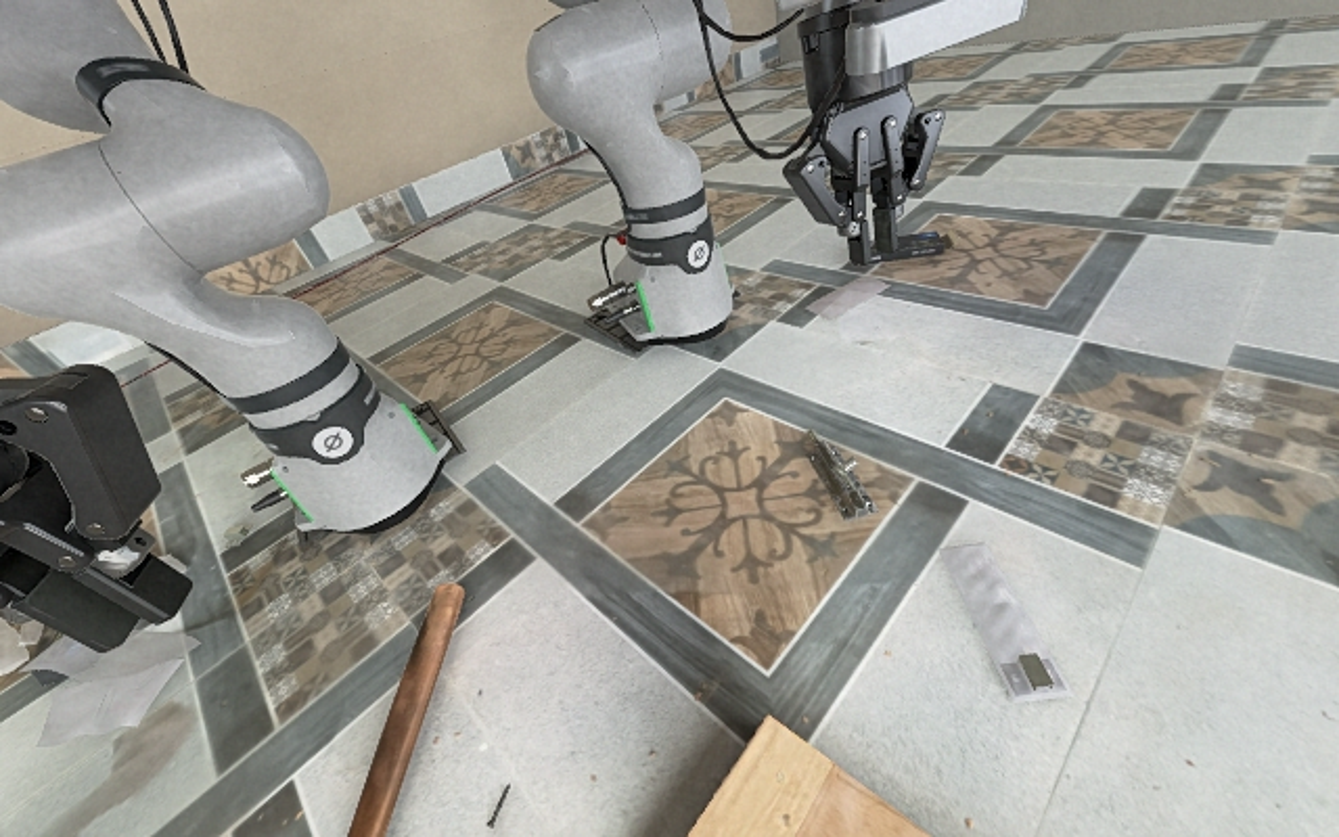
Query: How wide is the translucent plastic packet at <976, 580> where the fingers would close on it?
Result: 3.8cm
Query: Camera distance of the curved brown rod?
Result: 41.6cm
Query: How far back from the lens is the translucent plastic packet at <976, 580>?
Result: 42.8cm
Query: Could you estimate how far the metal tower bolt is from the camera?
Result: 54.8cm
